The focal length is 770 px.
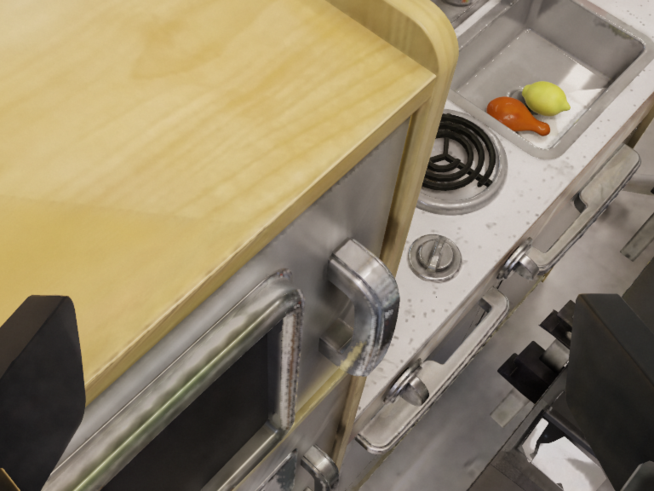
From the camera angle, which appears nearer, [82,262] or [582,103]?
[82,262]

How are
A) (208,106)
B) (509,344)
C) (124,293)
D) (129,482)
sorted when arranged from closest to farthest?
(124,293) → (208,106) → (129,482) → (509,344)

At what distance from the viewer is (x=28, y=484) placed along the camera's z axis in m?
0.112

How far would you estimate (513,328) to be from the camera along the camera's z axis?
1.344 metres

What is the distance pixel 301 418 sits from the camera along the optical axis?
48.1 cm

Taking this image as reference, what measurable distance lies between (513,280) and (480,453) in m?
0.346

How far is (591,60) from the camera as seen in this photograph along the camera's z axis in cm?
98.5

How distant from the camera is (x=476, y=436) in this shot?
1.242 m

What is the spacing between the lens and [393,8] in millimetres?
275

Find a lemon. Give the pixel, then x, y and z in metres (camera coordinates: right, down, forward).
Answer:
[551, 98], at (0.267, -0.175, 0.914)

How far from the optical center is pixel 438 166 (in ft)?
2.590

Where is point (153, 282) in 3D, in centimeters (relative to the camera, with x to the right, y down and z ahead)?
(-5.2, 1.1, 23.3)

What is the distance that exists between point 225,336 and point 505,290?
2.596ft

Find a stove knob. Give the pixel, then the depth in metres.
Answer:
(438,259), 0.731 metres

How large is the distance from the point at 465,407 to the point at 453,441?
0.063m

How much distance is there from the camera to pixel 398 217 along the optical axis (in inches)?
14.39

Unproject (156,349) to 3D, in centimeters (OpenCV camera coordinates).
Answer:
(-5.7, 3.4, 25.4)

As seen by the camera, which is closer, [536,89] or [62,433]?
[62,433]

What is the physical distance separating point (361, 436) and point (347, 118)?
0.576 m

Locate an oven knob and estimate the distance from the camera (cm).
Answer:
[524,262], 79.9 cm
